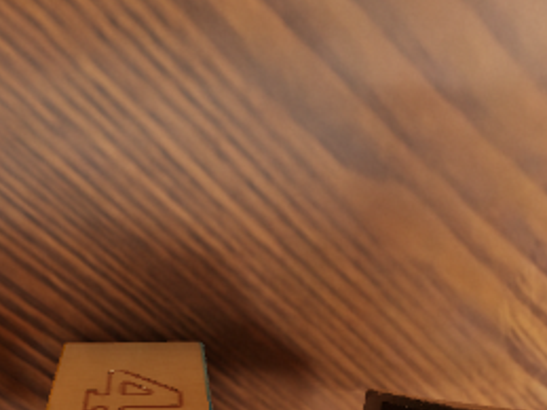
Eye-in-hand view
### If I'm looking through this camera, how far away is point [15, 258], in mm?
97 mm.

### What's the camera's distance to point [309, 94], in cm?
9.9 cm.

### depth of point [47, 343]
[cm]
10.5 cm.

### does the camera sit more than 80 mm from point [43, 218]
Yes.

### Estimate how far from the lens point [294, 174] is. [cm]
10.4 cm.

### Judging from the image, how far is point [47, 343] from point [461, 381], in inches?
3.7 in.

